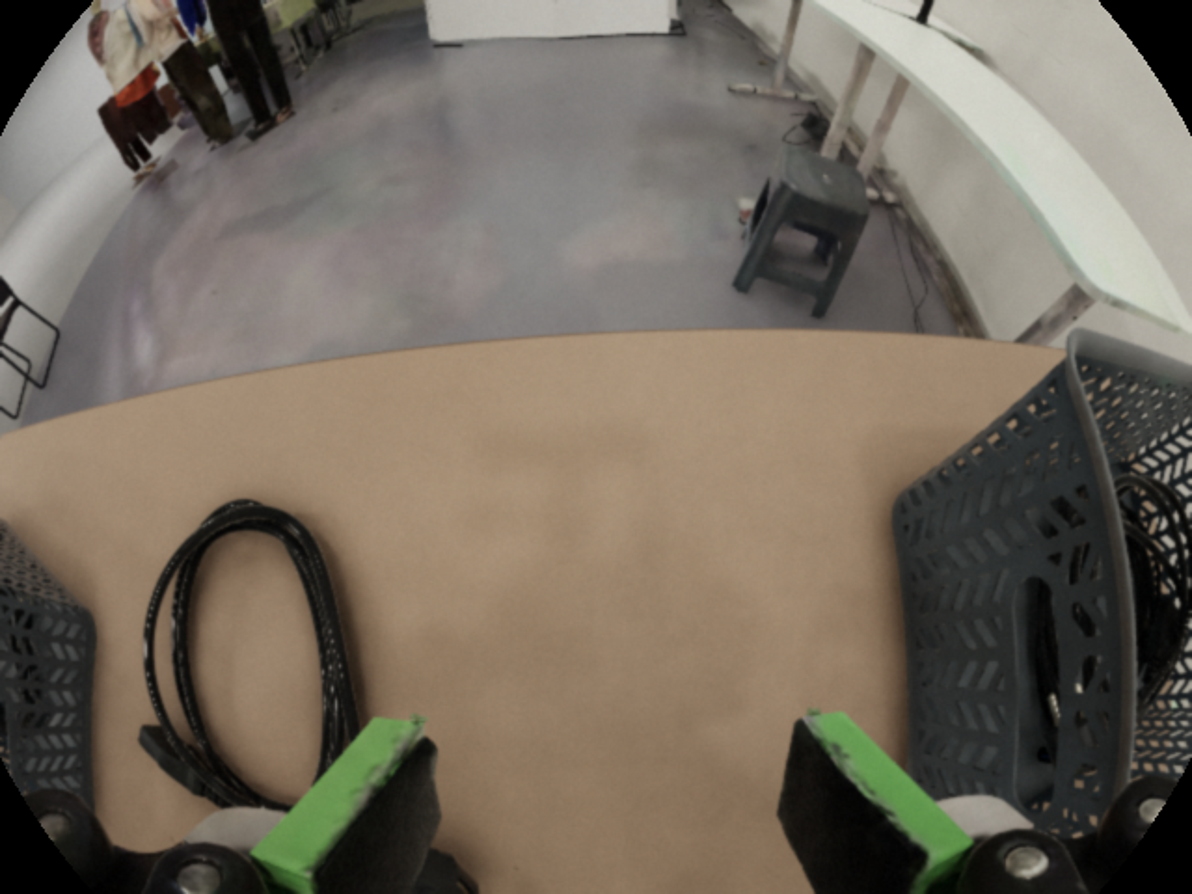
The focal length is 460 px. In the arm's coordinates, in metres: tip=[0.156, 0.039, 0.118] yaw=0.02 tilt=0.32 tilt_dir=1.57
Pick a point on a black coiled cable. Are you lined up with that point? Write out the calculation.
Black coiled cable: at (192, 768)
Spot straight below the gripper: (602, 686)
Error right in the picture ≈ -0.195 m
Error up in the picture ≈ -0.070 m
Picture right, in the arm's axes = (cos(yaw), sin(yaw)) = (cos(0.02), sin(0.02)) = (1.000, 0.020)
Picture up, in the arm's axes = (-sin(yaw), cos(yaw)) = (-0.020, 1.000)
Move = error right × picture right + error up × picture up = -0.195 × (1.000, 0.020) + (-0.070) × (-0.020, 1.000) = (-0.194, -0.074) m
Goal = tip + move = (0.156, 0.039) + (-0.194, -0.074) = (-0.038, -0.035) m
Length of the move = √((-0.194)² + (-0.074)²) = 0.208 m
Lined up (within 0.02 m)? 0.208 ≥ 0.02, so no
